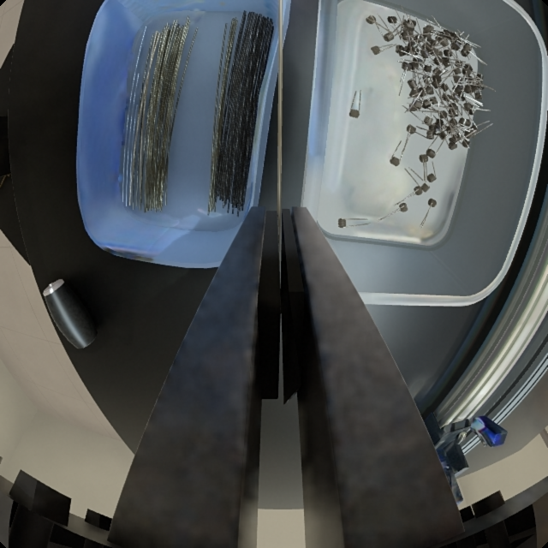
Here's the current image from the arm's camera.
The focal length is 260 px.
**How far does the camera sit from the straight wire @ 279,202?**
Close to 6.5 cm.

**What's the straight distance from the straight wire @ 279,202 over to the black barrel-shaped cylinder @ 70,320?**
Just about 16.6 cm.

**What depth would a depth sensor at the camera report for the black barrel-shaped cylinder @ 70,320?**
Estimated at 14.0 cm.

